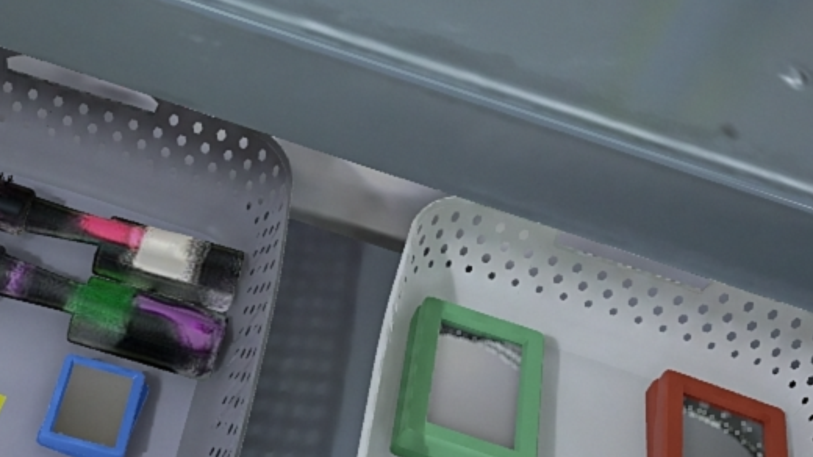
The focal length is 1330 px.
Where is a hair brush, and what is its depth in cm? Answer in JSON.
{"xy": [130, 327], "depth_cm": 68.8}
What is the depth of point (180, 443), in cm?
66.3
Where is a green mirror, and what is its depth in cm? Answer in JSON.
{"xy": [477, 423], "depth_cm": 69.1}
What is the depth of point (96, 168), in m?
0.77
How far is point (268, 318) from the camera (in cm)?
63.9
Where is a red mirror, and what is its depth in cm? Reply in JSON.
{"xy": [710, 424], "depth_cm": 72.8}
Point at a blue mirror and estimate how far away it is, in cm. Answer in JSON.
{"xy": [82, 407], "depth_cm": 65.0}
